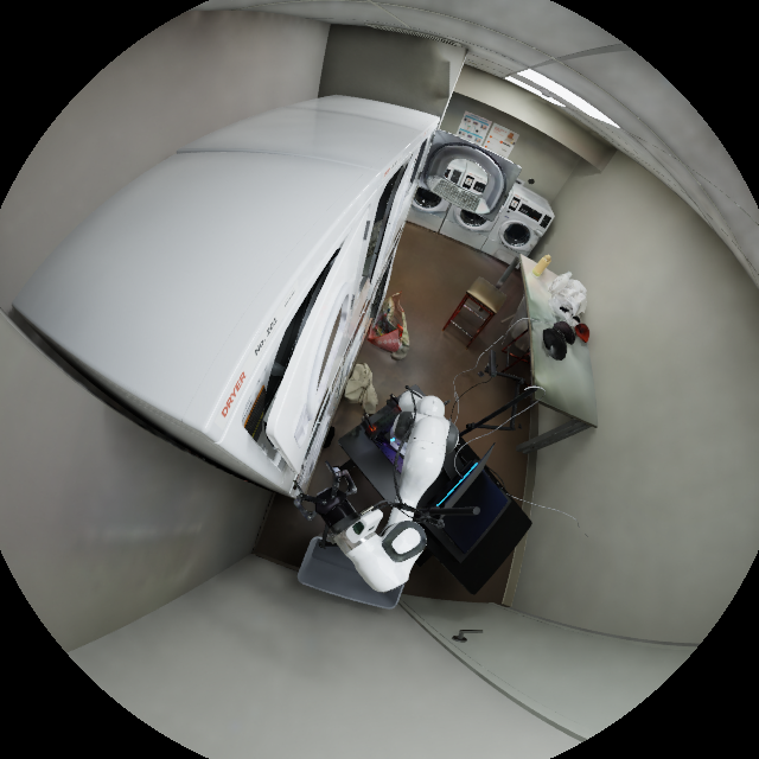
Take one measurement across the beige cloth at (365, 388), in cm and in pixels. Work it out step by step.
Physical span ~ 25.9 cm
Opposite edges: (347, 382), (375, 392)
Span in pixels = sqrt((375 - 347)**2 + (392 - 382)**2) = 30 px
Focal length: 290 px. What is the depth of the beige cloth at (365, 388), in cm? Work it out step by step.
Distance = focal length * physical span / span in pixels = 290 * 25.9 / 30 = 250.4 cm
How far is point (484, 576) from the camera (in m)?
1.29
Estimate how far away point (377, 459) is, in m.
1.50
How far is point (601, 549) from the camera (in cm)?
126.2
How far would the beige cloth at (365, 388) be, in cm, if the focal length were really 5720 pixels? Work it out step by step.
Distance = focal length * physical span / span in pixels = 5720 * 25.9 / 30 = 4938.3 cm
